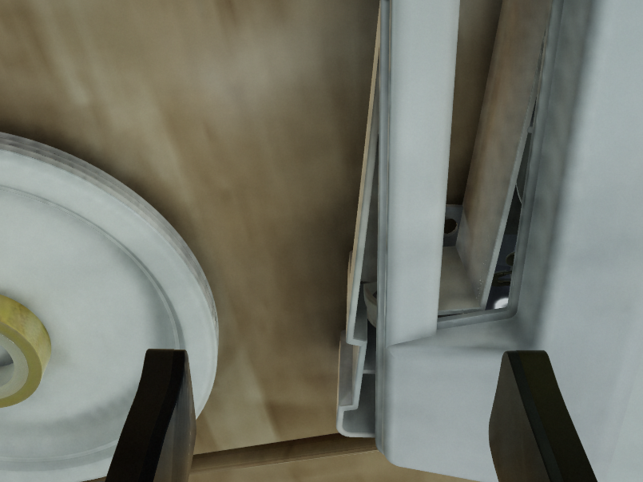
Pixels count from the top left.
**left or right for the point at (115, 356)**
Left

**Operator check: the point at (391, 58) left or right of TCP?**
Right

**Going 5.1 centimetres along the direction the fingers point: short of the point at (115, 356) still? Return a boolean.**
True

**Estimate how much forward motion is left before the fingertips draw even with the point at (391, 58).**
Approximately 7 centimetres

